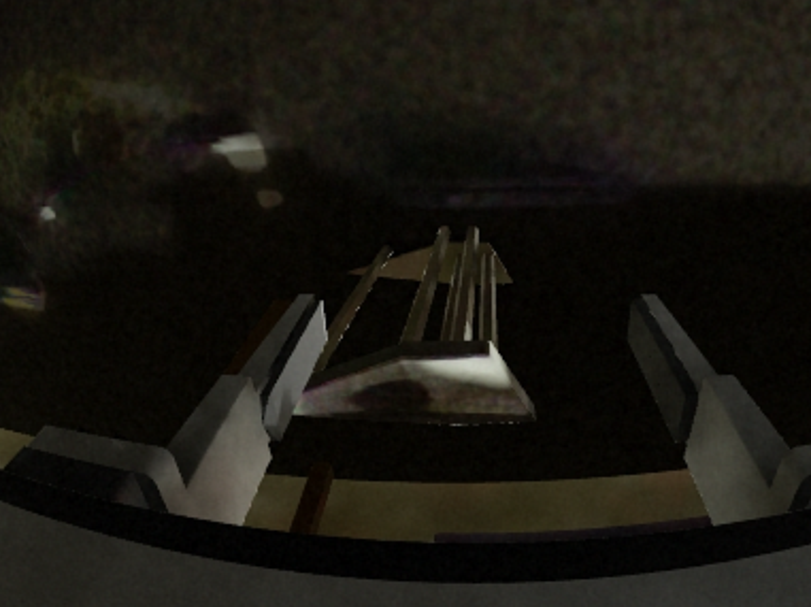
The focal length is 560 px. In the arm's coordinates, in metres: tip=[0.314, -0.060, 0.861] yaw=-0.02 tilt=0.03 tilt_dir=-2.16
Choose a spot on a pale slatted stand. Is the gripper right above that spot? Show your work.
Pale slatted stand: pixel (409, 388)
Where the gripper would land: (485, 71)
Offset right in the picture ≈ -0.075 m
Offset up in the picture ≈ -0.271 m
Picture right, in the arm's axes = (cos(yaw), sin(yaw)) = (cos(-0.02), sin(-0.02)) = (1.000, -0.020)
Picture up, in the arm's axes = (-sin(yaw), cos(yaw)) = (0.020, 1.000)
Move = offset right · picture right + offset up · picture up = -0.075 · (1.000, -0.020) + (-0.271) · (0.020, 1.000) = (-0.080, -0.270) m
Target = tip + move = (0.314, -0.060) + (-0.080, -0.270) = (0.234, -0.330) m
Distance to move = √((-0.080)² + (-0.270)²) = 0.282 m
Lined up (within 0.02 m)? 0.282 ≥ 0.02, so no
